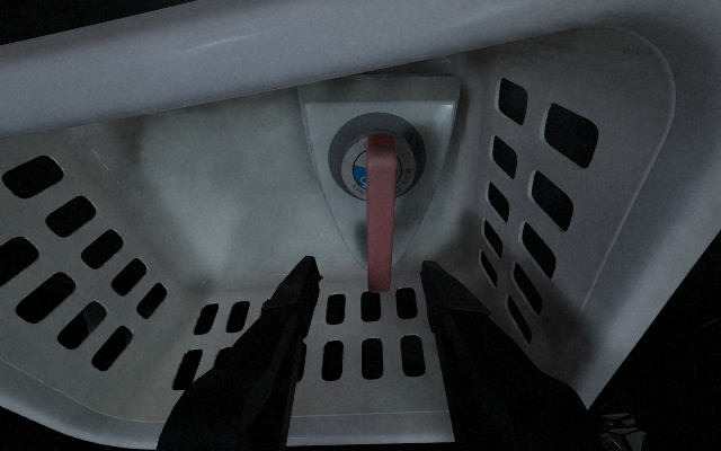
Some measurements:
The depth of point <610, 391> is 371 mm.
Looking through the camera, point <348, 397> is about 175 mm away.
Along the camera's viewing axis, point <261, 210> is 201 mm out.
